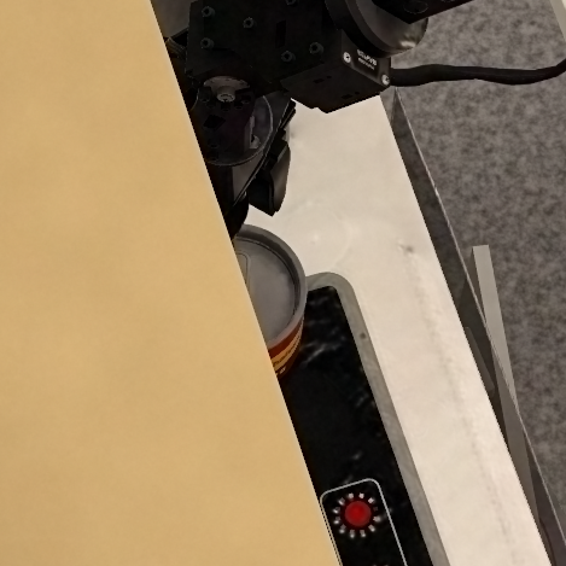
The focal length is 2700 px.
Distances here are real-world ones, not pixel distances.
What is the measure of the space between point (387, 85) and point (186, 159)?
0.33 m

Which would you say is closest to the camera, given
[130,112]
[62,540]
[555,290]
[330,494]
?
[62,540]

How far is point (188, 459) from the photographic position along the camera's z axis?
65.9 cm

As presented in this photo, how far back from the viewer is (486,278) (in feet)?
4.63

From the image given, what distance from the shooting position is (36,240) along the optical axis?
2.231 feet

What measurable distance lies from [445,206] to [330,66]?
3.356 feet

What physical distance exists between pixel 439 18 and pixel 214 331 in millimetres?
1422

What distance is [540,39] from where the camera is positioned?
2.07 meters

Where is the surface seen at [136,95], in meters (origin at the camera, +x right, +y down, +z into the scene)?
(-0.038, -0.048, 0.696)

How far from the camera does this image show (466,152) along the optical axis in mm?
2029

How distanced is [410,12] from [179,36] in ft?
0.42

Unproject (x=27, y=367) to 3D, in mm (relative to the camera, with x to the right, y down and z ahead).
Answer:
(-63, 21, 667)

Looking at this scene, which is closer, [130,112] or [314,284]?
[130,112]

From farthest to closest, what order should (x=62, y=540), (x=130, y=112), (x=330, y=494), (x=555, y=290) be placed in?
(x=555, y=290)
(x=330, y=494)
(x=130, y=112)
(x=62, y=540)

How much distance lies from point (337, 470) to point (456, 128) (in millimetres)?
814

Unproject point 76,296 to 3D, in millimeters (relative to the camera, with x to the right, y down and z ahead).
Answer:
(-52, 3, 675)

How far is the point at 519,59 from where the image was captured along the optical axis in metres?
2.06

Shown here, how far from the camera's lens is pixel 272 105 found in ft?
3.83

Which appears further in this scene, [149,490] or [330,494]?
[330,494]

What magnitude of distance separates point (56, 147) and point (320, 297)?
60.4cm

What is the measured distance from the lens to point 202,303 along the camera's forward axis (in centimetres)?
67.5

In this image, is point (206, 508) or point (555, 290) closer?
point (206, 508)

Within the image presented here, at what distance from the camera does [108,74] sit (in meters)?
0.70
